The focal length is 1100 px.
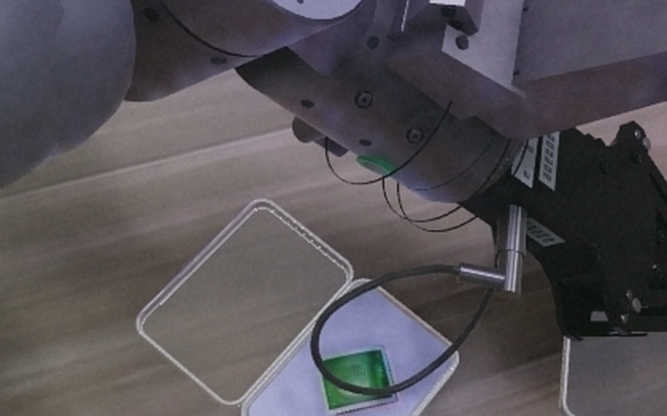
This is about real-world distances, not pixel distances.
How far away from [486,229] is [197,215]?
5.16 inches

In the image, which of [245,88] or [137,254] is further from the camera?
[245,88]

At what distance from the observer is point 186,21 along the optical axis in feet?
0.940

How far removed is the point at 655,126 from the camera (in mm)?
536

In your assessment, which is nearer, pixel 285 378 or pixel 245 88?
pixel 285 378

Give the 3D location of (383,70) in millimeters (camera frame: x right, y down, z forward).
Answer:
(15, -41, 328)

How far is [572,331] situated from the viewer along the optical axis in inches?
16.48

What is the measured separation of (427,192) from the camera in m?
0.372

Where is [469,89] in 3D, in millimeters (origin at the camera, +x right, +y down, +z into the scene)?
(41, -36, 329)

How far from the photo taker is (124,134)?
0.514 m

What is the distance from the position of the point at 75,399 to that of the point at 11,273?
0.063m

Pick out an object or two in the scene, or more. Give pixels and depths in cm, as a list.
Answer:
- hinged plastic container (266, 254): 49.1 cm

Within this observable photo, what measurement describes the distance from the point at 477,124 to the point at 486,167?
0.017 meters

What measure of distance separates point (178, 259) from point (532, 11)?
8.57 inches

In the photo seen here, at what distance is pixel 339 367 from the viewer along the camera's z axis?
0.460 m

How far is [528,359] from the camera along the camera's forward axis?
479 mm

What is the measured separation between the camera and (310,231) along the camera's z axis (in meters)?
0.499
